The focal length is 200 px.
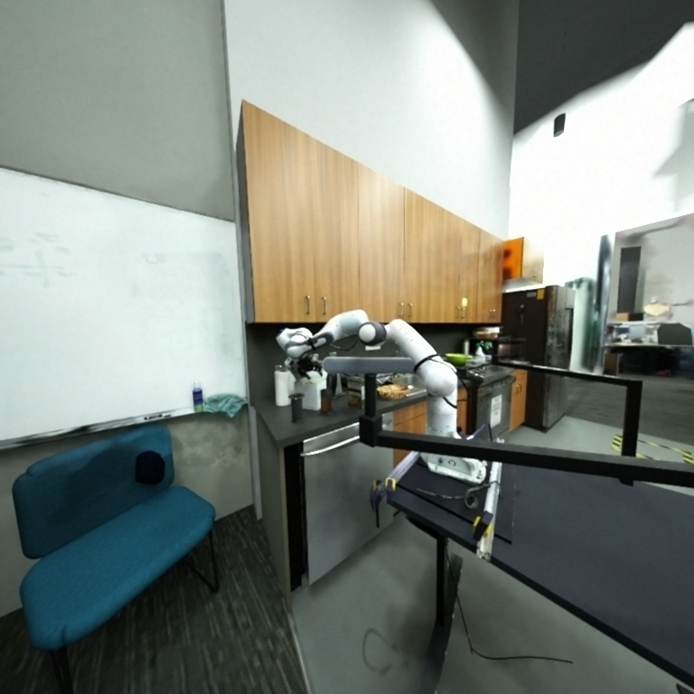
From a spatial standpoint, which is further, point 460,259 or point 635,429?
point 460,259

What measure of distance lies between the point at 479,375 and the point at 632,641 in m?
1.48

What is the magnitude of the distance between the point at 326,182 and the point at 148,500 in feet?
6.68

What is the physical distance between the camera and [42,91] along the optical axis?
0.94 meters

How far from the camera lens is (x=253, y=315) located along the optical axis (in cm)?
108.4

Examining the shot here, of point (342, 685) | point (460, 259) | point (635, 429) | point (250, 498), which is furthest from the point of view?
point (460, 259)

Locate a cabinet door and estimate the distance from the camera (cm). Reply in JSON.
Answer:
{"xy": [342, 223], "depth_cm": 131.3}

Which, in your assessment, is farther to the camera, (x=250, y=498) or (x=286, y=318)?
(x=250, y=498)

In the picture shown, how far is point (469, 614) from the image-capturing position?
3.069ft

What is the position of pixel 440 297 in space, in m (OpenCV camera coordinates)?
(0.897, -0.472, 1.947)

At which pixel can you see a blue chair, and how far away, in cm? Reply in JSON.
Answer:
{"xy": [78, 508], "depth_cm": 87.5}

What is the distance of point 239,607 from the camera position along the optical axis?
976mm

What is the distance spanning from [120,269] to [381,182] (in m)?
1.70

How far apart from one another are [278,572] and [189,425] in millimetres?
976

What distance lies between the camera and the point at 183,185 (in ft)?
4.02

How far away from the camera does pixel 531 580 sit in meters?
0.43

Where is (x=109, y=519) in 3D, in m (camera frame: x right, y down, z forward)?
(-1.119, 0.812, 0.957)

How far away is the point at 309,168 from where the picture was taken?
116.7 cm

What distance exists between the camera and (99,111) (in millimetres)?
1031
